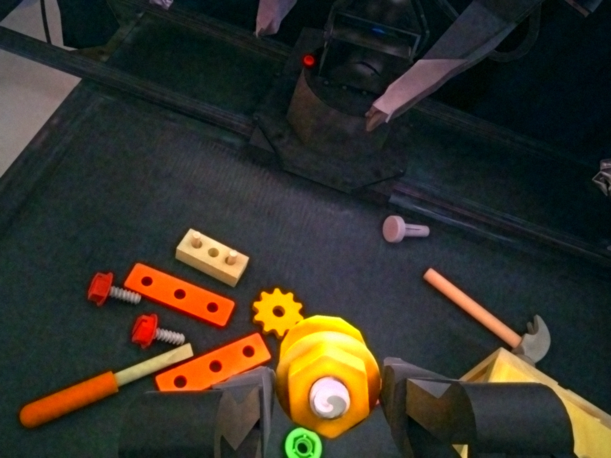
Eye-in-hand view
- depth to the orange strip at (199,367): 55 cm.
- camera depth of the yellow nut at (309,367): 17 cm.
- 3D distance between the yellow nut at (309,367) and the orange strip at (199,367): 40 cm.
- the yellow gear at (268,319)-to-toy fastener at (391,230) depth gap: 10 cm.
